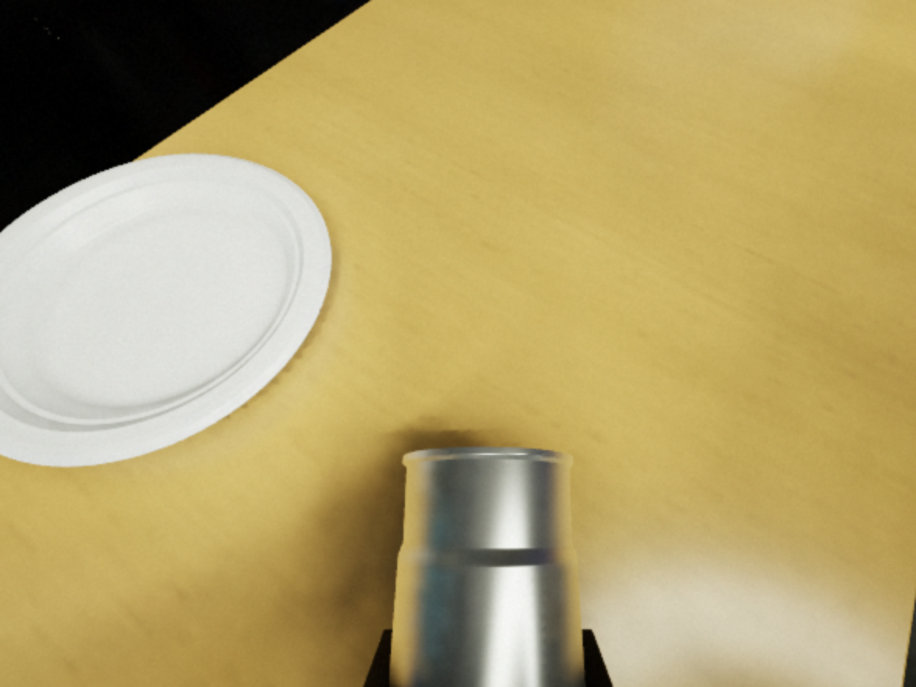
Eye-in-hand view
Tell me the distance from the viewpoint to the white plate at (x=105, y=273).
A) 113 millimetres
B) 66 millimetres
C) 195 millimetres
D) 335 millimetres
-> C
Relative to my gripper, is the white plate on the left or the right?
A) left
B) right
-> A
